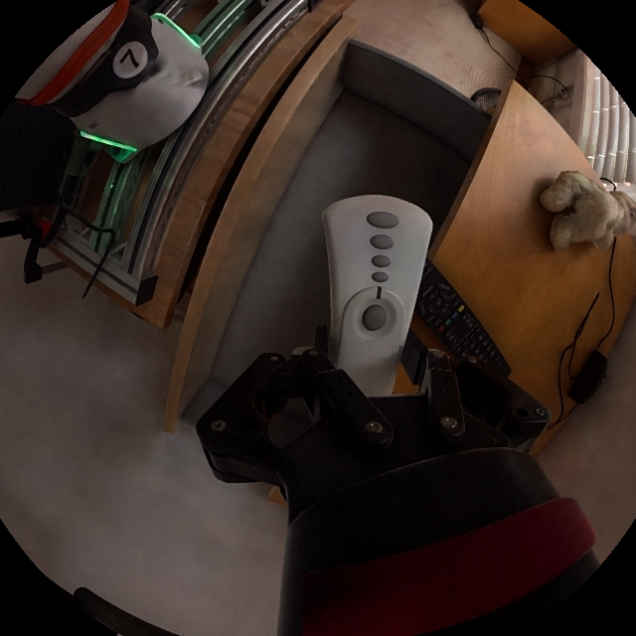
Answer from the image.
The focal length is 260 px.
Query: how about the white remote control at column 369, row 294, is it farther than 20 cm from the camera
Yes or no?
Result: No
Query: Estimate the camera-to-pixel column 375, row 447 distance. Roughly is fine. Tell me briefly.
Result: Roughly 7 cm.
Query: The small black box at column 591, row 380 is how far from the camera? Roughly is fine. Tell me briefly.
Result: Approximately 26 cm.
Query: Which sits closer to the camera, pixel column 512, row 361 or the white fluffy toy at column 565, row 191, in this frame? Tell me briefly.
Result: Should be the white fluffy toy at column 565, row 191.
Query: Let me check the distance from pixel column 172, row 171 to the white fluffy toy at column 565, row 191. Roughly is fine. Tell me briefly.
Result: Somewhere around 46 cm.
